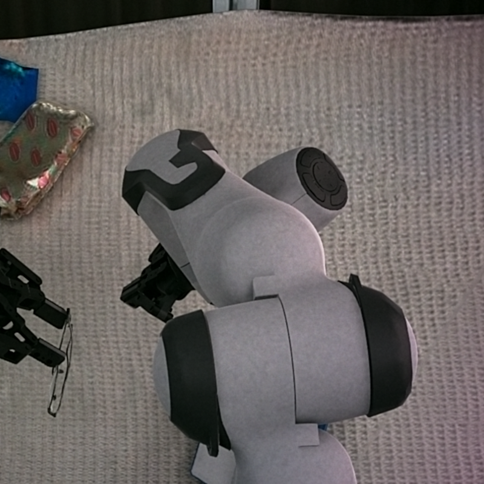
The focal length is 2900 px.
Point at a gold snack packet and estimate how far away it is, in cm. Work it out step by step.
Pixel: (55, 139)
Edges: (6, 134), (54, 181)
Size in the image = √((54 − 6)² + (181 − 134)²) = 67 px
Physical size ≈ 7.9 cm
Depth = focal length × physical size ÷ size in the image = 2900 × 7.9 ÷ 67 = 341.9 cm
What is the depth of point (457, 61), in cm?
343.6
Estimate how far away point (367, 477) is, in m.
3.123
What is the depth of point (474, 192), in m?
3.332
